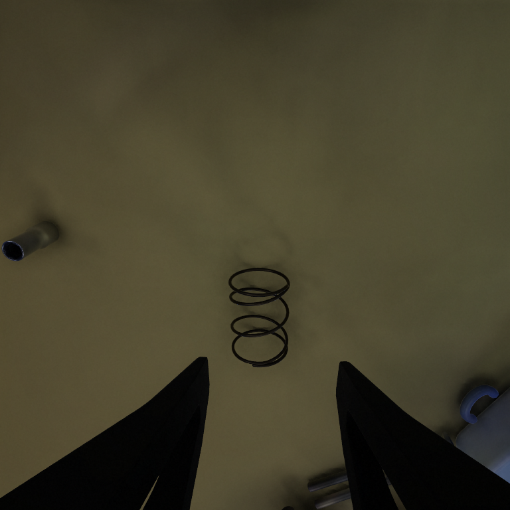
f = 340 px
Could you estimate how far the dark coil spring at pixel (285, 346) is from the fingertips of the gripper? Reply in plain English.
approx 5.1 cm
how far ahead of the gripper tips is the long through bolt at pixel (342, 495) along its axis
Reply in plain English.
The long through bolt at pixel (342, 495): 5.8 cm.
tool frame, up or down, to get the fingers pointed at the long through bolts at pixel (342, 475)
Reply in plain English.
Go down.
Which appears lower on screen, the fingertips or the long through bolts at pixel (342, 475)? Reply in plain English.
The long through bolts at pixel (342, 475) is lower in the 2D image.
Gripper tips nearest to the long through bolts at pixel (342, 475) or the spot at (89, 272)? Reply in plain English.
The spot at (89, 272) — that one's closer.
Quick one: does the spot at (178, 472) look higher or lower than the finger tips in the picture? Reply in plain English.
The spot at (178, 472) is lower in the picture.
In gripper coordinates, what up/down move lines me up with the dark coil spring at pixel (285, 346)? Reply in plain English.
You'd move 2.5 cm down.
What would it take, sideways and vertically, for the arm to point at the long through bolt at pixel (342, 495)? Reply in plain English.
It needs 5.0 cm right and 15.6 cm down.
